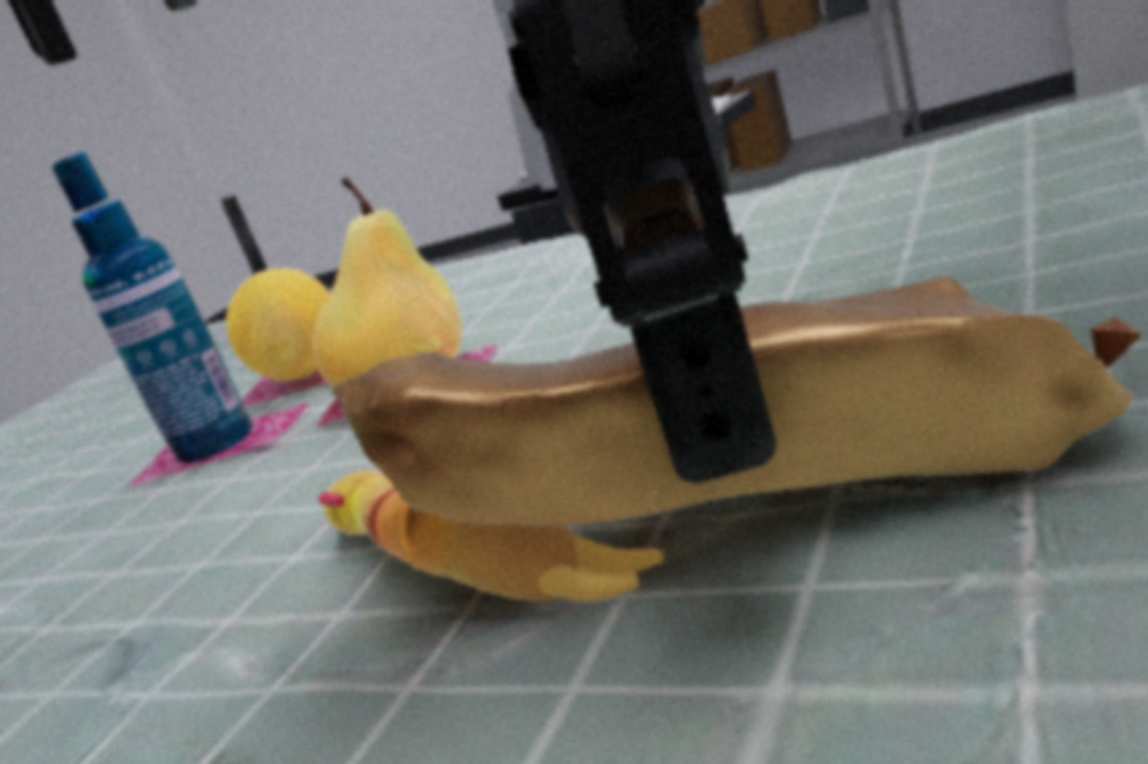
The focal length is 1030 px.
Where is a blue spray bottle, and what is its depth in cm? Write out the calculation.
Pixel: (168, 337)
Endpoints: (116, 350), (198, 309)
Size in the image = √((198 − 116)² + (350 − 309)²) = 92 px
Real size ≈ 4.4 cm
Distance = focal length × real size / size in the image = 1030 × 4.4 / 92 = 49.3 cm
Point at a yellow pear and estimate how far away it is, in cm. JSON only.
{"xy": [366, 324], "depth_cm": 46.9}
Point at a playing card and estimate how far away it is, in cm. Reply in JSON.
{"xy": [270, 431], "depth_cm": 52.3}
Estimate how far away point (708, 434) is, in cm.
21.2
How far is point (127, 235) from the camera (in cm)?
48.5
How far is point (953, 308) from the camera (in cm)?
24.5
